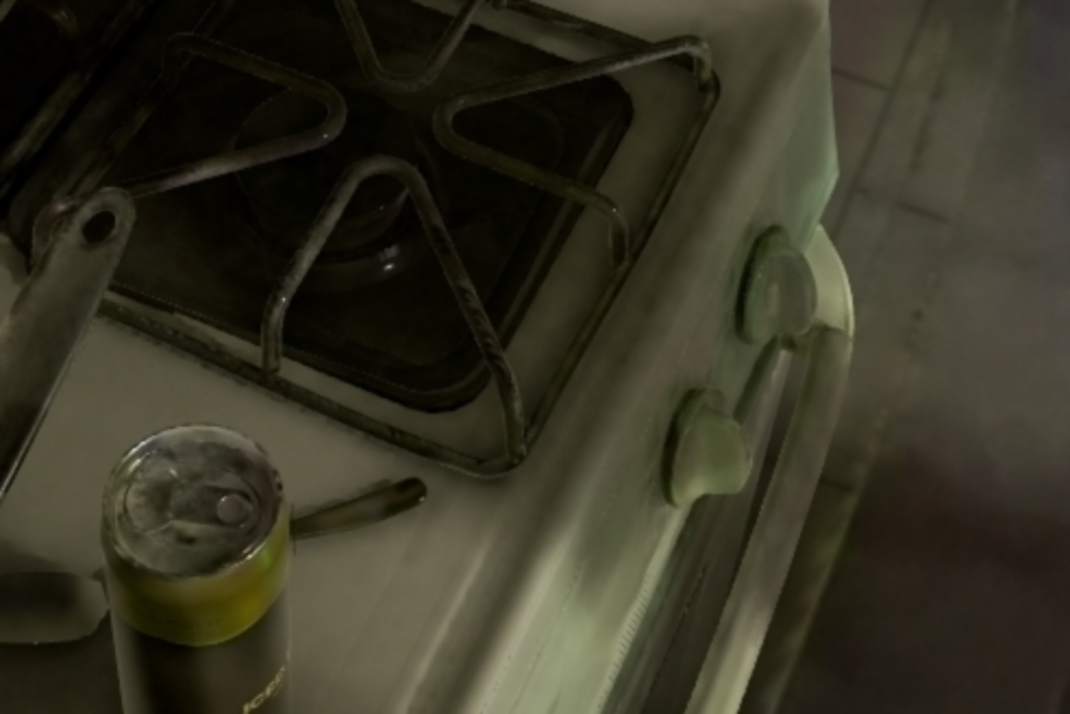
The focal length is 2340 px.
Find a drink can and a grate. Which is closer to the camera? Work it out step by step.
Drink can: pixel (225, 647), depth ≈ 71.8 cm
Grate: pixel (516, 442), depth ≈ 87.6 cm
Comparison: 71.8 < 87.6
Closer to the camera: drink can
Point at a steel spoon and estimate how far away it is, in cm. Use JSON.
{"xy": [55, 621], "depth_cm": 82.6}
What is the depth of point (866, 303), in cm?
207.9
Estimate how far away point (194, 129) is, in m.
1.007
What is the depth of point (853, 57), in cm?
227.3
